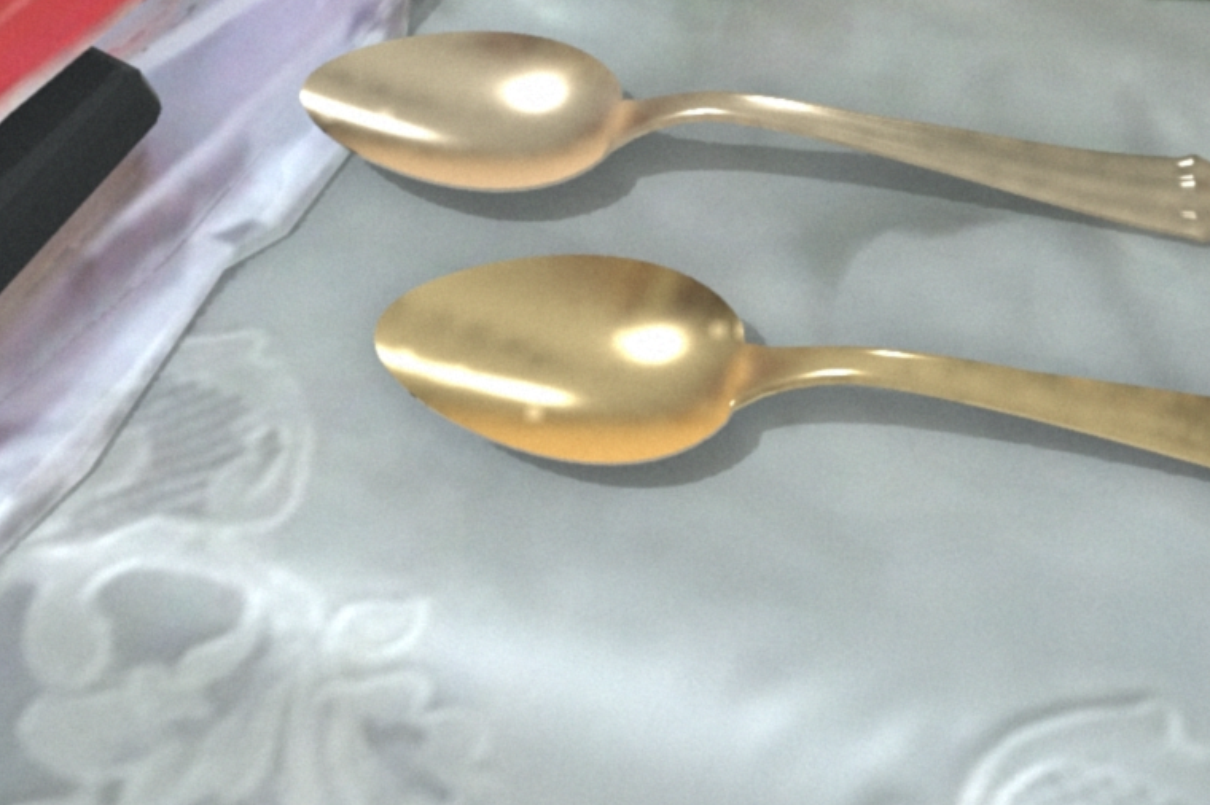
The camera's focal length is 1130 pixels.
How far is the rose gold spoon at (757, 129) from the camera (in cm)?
19.0
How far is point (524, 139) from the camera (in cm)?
19.6
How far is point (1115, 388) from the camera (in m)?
0.157
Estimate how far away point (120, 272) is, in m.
0.177
